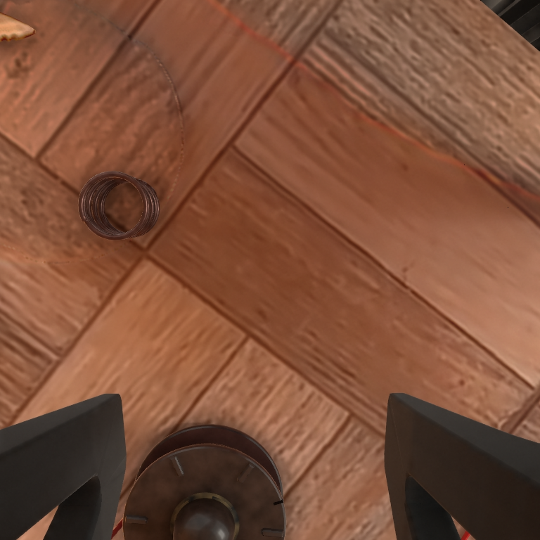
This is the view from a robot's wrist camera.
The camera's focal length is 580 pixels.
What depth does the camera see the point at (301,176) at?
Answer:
about 8.4 inches
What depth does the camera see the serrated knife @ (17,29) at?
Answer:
about 7.9 inches
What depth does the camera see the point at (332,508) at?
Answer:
about 8.8 inches
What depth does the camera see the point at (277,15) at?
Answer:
about 8.2 inches
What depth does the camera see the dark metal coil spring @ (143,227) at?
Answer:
about 7.7 inches
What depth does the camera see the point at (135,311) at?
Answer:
about 8.5 inches
